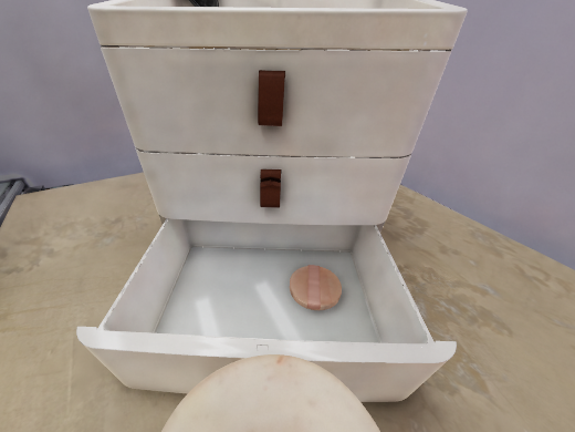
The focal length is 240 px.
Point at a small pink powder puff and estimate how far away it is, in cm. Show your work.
Position in the image: (320, 295)
Endpoints: (289, 287), (341, 287)
Size in pixels = 341 - 289 = 52 px
Actual size ≈ 5.9 cm
Depth = focal length · actual size / size in pixels = 240 · 5.9 / 52 = 27.2 cm
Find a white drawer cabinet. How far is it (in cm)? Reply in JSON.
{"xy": [242, 174], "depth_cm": 23.4}
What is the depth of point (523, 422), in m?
0.196
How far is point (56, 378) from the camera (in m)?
0.219
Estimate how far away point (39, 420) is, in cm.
19.5
